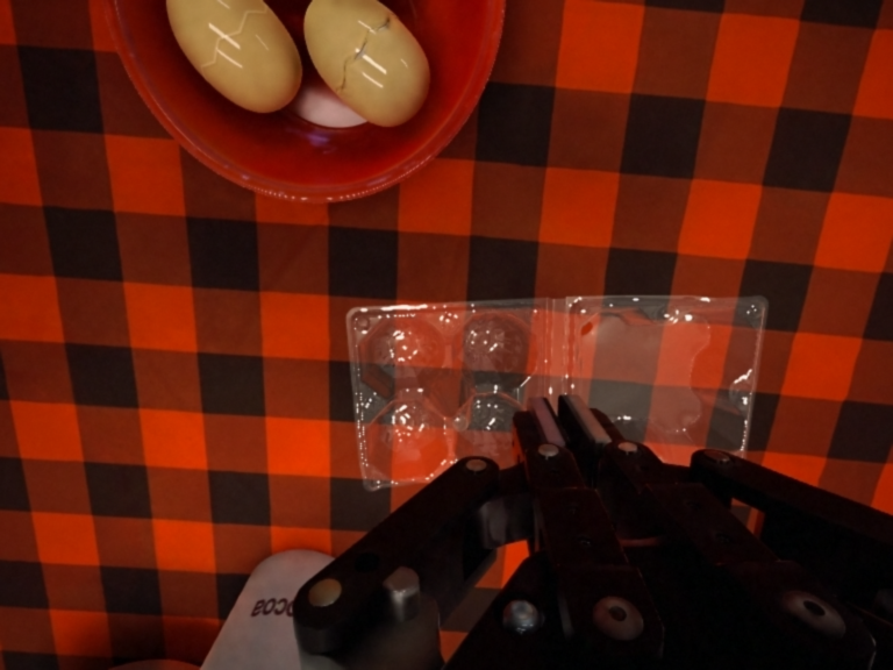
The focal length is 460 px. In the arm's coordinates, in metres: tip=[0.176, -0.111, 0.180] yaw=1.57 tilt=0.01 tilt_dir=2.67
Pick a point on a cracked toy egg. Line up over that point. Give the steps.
Cracked toy egg: at (326, 48)
Where the gripper would land: (509, 341)
Error right in the image ~ -0.087 m
Error up in the image ~ 0.145 m
Image right, in the arm's axes = (cos(yaw), sin(yaw)) = (cos(1.57), sin(1.57)) = (0.001, 1.000)
Image up, in the arm's axes = (-sin(yaw), cos(yaw)) = (-1.000, 0.001)
Move = error right * image right + error up * image up = -0.087 * (0.001, 1.000) + 0.145 * (-1.000, 0.001) = (-0.145, -0.087) m
New position = tip + move = (0.176, -0.111) + (-0.145, -0.087) = (0.031, -0.198) m
Length of the move = sqrt((-0.145)**2 + (-0.087)**2) = 0.169 m
Lined up before moving (within 0.02 m)? 0.169 >= 0.02, so no
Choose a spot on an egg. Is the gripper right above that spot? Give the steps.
Egg: at (223, 50)
Where the gripper would land: (509, 341)
Error right in the image ~ -0.130 m
Error up in the image ~ 0.143 m
Image right, in the arm's axes = (cos(yaw), sin(yaw)) = (cos(1.57), sin(1.57)) = (0.001, 1.000)
Image up, in the arm's axes = (-sin(yaw), cos(yaw)) = (-1.000, 0.001)
Move = error right * image right + error up * image up = -0.130 * (0.001, 1.000) + 0.143 * (-1.000, 0.001) = (-0.143, -0.130) m
New position = tip + move = (0.176, -0.111) + (-0.143, -0.130) = (0.033, -0.241) m
Length of the move = sqrt((-0.143)**2 + (-0.130)**2) = 0.193 m
Lined up (within 0.02 m)? 0.193 >= 0.02, so no
